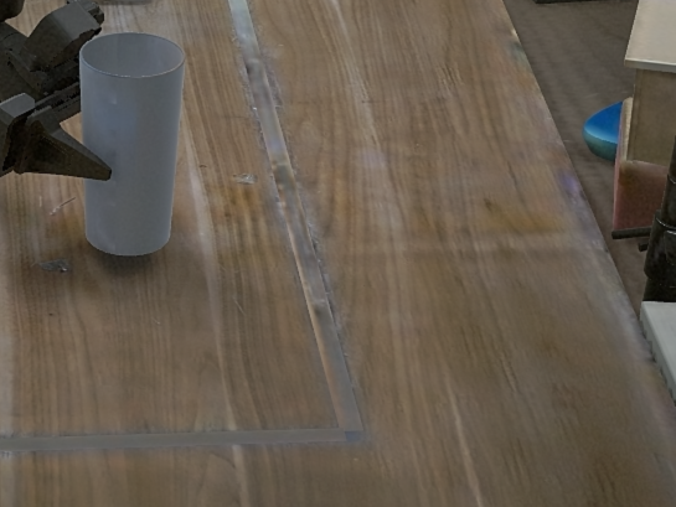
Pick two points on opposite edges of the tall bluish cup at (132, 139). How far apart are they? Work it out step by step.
Real size ≈ 18.4 cm
Endpoints: (132, 32), (132, 255)
Size in pixels = 255 - 32 = 223 px
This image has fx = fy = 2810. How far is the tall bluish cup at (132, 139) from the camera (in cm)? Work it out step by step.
Depth = focal length · real size / size in pixels = 2810 · 18.4 / 223 = 231.9 cm
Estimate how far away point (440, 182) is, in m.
2.507
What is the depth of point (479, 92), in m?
2.674
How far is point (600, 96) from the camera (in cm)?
287.9
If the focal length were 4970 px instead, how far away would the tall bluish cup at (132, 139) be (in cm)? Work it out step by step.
Depth = focal length · real size / size in pixels = 4970 · 18.4 / 223 = 410.1 cm
